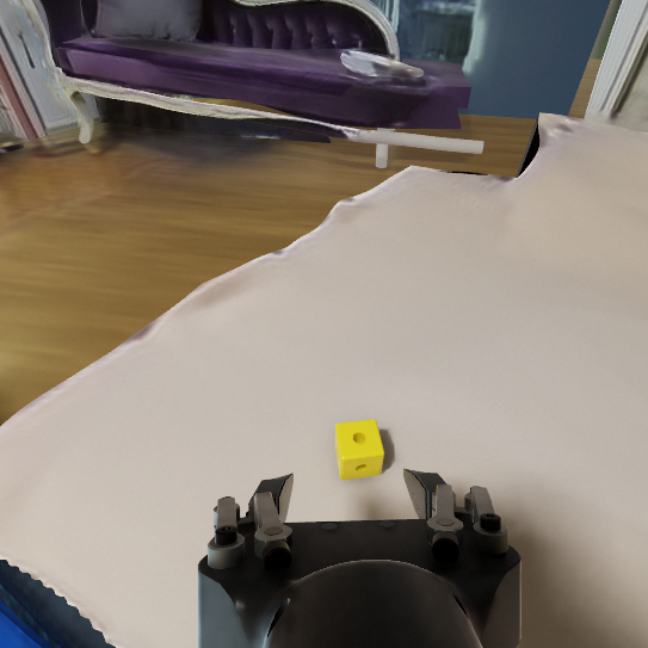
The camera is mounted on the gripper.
Question: how much sideways and how much vertical for the gripper to target the surface at (x=341, y=439)
(Unit: cm) Digits only. Count right and down as positive.
Answer: (-0.3, -0.2)

Question: Fingertips to the yellow cube block located at (x=369, y=452), what's the distance? (Unit: cm) Digits only.
Answer: 7.9

Question: After a 10 cm push forward along its pointing axis, is the end effector still shy of the surface at (x=341, y=439)?
Answer: no

Question: Give the horizontal offset in the image from the fingertips to the surface at (x=359, y=439). (Unit: cm) Digits only. Positive means right.
Answer: 1.2

Question: how far do the fingers have to go forward to get to the surface at (x=359, y=439)
(Unit: cm) Digits only.
Answer: 9.6

Question: The surface at (x=353, y=440): how far in front of the fingers, along the direction the hand points? (Unit: cm) Digits only.
Answer: 8.4

Question: Verify: TCP axis passes within 2 cm of the surface at (x=353, y=440).
Answer: yes

